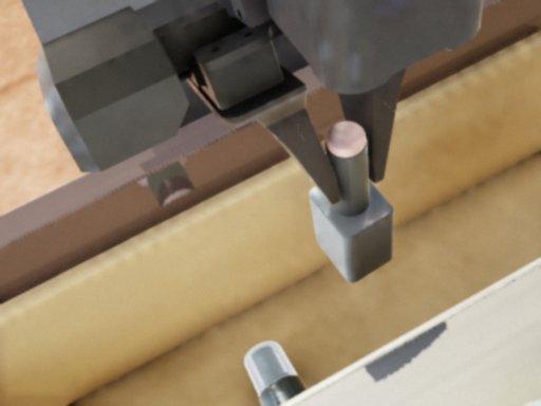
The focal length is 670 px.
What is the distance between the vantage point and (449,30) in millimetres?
169

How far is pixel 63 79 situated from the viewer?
196 millimetres

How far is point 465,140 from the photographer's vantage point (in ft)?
1.358

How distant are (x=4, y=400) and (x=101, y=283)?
10.5cm

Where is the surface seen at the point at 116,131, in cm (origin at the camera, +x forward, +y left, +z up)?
(19.9, 4.6, 2.1)

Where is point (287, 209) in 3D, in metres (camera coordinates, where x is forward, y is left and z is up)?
(0.377, -0.010, -0.004)

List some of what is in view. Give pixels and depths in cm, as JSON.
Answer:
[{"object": "gel bottle", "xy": [366, 247], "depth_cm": 29.9}]

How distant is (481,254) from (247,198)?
0.179m

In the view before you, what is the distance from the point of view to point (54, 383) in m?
0.397

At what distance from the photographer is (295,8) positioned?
167 millimetres

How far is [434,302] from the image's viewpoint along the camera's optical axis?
0.426 metres

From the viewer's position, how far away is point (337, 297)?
43.8 cm

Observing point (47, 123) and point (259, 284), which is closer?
point (259, 284)

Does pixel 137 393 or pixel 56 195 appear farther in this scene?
pixel 137 393

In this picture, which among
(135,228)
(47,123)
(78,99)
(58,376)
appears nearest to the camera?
(78,99)

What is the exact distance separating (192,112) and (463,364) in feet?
0.799

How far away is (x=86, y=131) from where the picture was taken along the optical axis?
195 millimetres
